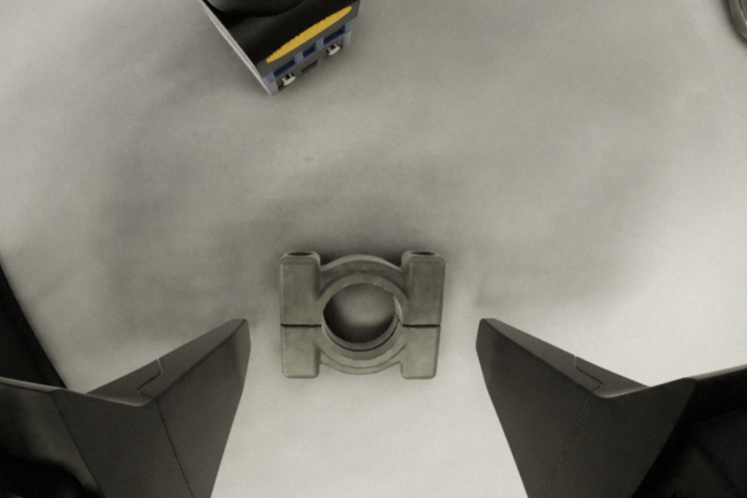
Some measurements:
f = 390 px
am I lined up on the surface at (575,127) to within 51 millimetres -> No.
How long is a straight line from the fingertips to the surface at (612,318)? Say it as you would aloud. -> One hundred four millimetres.
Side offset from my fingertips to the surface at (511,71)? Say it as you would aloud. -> Right by fifty-one millimetres.
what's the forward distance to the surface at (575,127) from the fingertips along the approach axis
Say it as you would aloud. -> Twenty-nine millimetres.
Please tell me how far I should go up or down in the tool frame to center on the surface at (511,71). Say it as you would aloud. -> Up by eighty-one millimetres.
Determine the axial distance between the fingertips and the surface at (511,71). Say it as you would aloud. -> Thirty-one millimetres.
